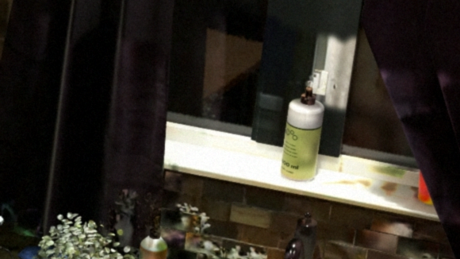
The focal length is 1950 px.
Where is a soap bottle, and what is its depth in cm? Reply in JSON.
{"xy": [297, 160], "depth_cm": 448.9}
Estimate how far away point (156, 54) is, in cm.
436.3
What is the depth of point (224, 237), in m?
4.598
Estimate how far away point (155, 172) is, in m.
4.482
